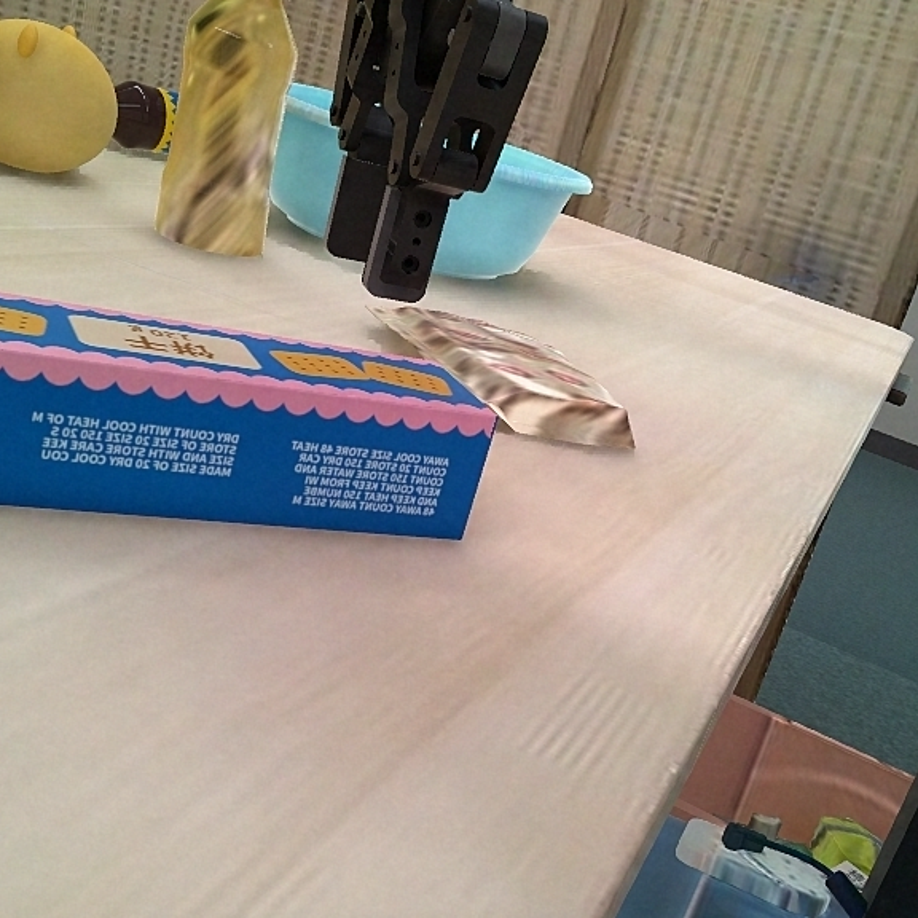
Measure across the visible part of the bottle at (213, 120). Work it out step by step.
Actual size ≈ 6.1 cm
Opposite edges: (175, 114), (280, 132)
Size in the image = √((280 − 175)² + (132 − 114)²) = 107 px
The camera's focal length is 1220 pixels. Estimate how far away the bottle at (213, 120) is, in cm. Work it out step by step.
Depth = focal length × actual size ÷ size in the image = 1220 × 6.1 ÷ 107 = 69.6 cm
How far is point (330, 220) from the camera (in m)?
0.464
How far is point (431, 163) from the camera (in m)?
0.384
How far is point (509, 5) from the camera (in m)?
0.365
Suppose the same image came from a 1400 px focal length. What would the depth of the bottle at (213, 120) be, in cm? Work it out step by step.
Depth = focal length × actual size ÷ size in the image = 1400 × 6.1 ÷ 107 = 79.8 cm
